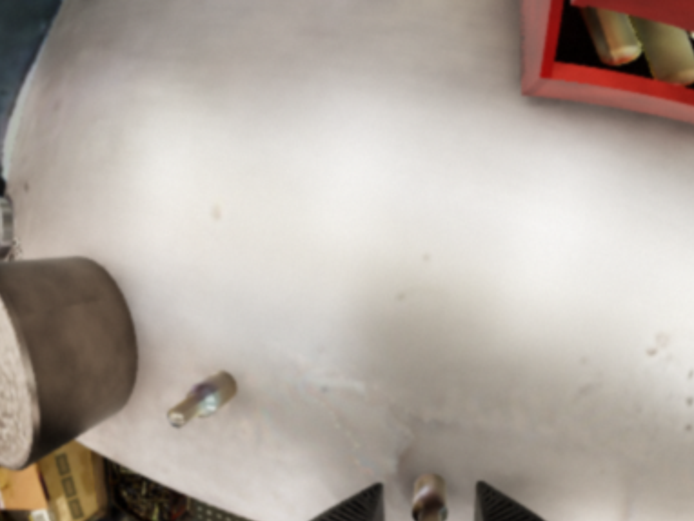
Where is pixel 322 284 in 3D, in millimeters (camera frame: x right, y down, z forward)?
(-10, 10, 178)

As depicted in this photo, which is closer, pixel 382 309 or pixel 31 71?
pixel 382 309

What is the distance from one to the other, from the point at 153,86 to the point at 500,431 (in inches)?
9.30

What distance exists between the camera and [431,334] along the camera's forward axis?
169 mm

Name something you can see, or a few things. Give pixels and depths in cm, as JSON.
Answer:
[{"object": "stepped metal cylinder", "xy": [429, 501], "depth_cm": 14.8}, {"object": "grey cylinder", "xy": [28, 369], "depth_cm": 13.0}]

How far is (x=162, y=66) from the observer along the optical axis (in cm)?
19.5

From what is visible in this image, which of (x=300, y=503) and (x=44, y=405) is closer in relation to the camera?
(x=44, y=405)

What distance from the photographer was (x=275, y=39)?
18.2 centimetres

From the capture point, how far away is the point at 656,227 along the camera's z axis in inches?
5.80

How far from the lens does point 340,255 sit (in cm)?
17.6

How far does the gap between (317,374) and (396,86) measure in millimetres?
127

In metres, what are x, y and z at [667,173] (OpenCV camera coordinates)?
(0.135, -0.044, 0.145)

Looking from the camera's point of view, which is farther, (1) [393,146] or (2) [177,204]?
(2) [177,204]

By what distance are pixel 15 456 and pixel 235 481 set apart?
0.111 m

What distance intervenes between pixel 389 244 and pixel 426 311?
31 mm

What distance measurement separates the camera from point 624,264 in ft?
0.495

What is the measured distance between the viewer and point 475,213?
0.165 metres

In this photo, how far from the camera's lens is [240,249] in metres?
0.186
